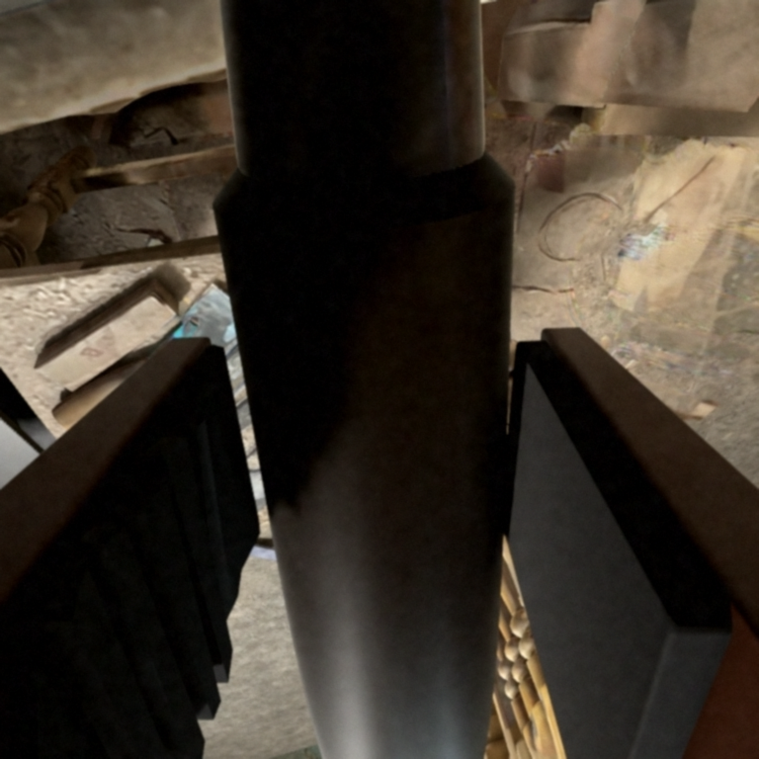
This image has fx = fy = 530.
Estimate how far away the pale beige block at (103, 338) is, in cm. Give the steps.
True size ~ 13.6 cm
Edge pixels: (48, 377), (170, 293)
Apparent size = sqrt((170 - 48)**2 + (377 - 293)**2) = 148 px
Depth = focal length * true size / apparent size = 530 * 13.6 / 148 = 48.7 cm
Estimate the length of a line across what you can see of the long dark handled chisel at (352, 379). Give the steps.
True size ~ 2.5 cm
Edge pixels: (244, 379), (508, 379)
Apparent size = 508 - 244 = 264 px
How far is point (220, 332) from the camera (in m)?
0.493
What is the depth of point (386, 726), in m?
0.068
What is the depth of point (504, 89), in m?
0.705
